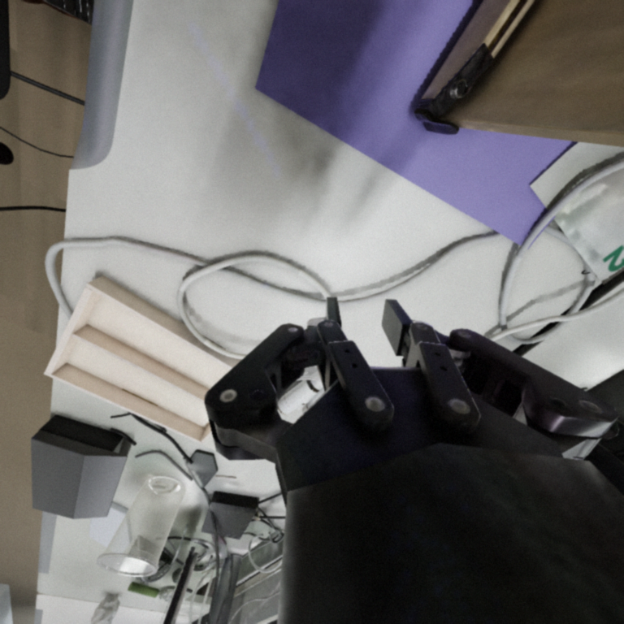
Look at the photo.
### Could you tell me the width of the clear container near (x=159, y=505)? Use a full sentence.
Width-wise, the clear container near (x=159, y=505) comes in at 9.9 cm.

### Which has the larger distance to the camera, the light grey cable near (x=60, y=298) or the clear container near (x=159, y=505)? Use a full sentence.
Measured from the camera, the farther of the light grey cable near (x=60, y=298) and the clear container near (x=159, y=505) is the clear container.

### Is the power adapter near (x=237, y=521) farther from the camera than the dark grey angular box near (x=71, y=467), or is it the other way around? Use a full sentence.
Comparing the power adapter near (x=237, y=521) with the dark grey angular box near (x=71, y=467), the object at greater depth is the power adapter.

